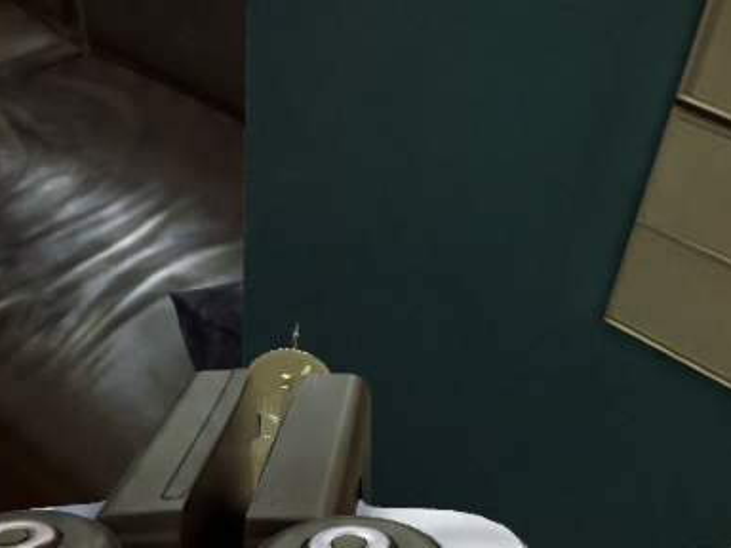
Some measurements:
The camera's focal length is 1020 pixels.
point (617, 303) distance to camera = 303 millimetres
estimated depth of point (379, 465) = 445 millimetres
depth at point (217, 497) = 78 millimetres
true distance point (518, 176) to point (164, 539) = 267 millimetres
distance point (280, 90) to point (379, 465) = 173 millimetres
